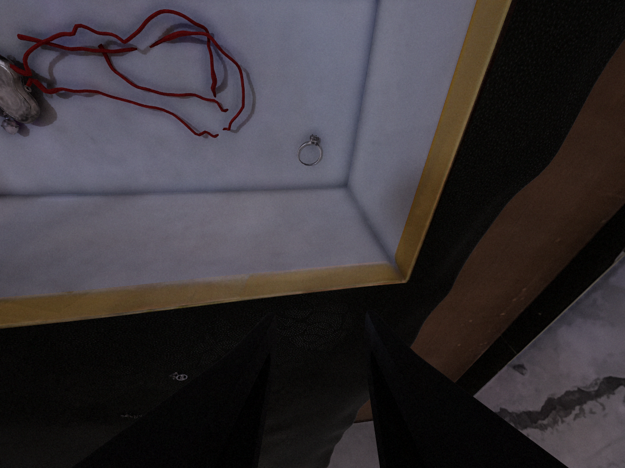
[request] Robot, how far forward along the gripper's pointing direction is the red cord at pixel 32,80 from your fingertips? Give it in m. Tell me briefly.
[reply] Something like 0.085 metres.
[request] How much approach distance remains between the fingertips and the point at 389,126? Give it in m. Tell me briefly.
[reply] 0.094 metres more.
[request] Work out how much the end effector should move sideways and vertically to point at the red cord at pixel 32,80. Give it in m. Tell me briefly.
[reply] Jog 0.160 metres left and 0.090 metres up.
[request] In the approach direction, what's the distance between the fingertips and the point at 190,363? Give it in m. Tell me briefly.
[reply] Estimated 0.148 metres.
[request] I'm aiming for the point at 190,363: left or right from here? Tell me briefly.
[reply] Left!
